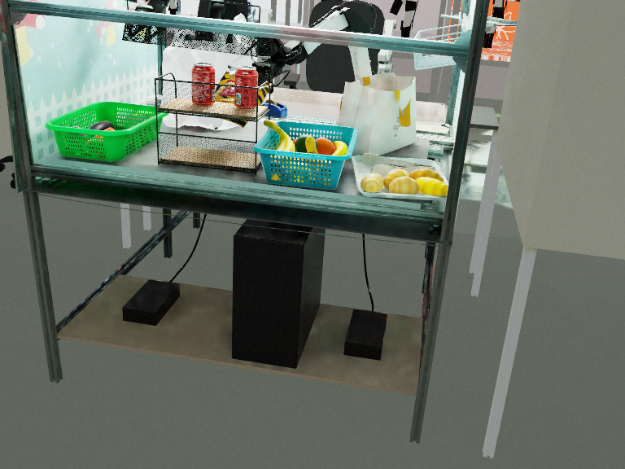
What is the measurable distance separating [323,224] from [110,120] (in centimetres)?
88.4

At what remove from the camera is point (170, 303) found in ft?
7.669

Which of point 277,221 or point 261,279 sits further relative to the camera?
point 261,279

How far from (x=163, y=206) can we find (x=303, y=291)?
48.0 cm

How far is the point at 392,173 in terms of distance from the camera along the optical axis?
5.973 ft

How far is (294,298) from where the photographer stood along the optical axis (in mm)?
1951

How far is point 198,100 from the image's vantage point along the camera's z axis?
189.5 centimetres

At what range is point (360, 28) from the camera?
2.243m

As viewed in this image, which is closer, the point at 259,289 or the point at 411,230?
the point at 411,230

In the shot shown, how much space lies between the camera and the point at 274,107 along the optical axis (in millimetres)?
2539

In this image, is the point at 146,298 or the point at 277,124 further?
the point at 146,298

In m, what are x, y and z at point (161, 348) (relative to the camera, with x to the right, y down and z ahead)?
(-0.482, 0.363, 2.110)

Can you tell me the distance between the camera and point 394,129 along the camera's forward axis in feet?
7.076

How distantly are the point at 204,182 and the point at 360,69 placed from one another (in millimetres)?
799

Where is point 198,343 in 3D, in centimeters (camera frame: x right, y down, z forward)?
(-36.9, 35.4, 214.9)

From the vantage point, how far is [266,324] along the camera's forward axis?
2.002m

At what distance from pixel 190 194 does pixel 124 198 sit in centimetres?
21.2
